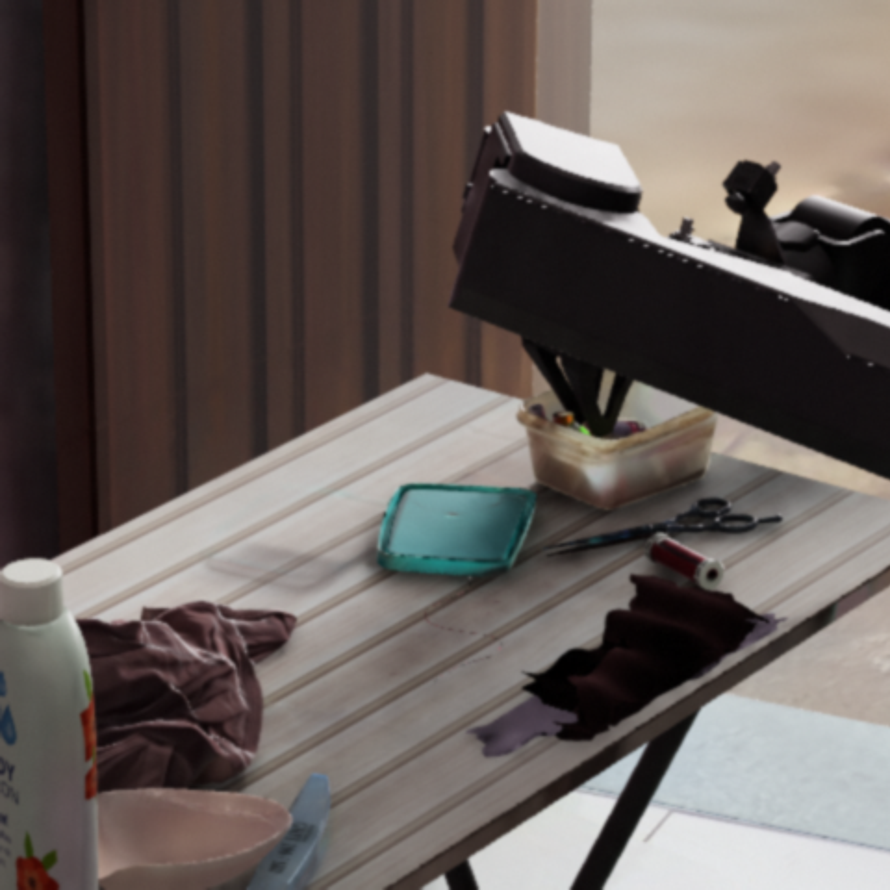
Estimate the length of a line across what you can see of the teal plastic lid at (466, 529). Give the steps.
Actual size ≈ 10.1 cm
Opposite edges: (382, 524), (526, 534)
Apparent size = √((526 − 382)² + (534 − 524)²) = 144 px
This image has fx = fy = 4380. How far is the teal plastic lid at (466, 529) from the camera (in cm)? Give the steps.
Depth = focal length × actual size / apparent size = 4380 × 10.1 / 144 = 307.2 cm
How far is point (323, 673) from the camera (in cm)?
271.4
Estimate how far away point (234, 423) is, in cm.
349.6
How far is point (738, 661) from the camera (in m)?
2.742
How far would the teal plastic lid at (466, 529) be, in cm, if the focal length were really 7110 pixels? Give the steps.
Depth = focal length × actual size / apparent size = 7110 × 10.1 / 144 = 498.7 cm
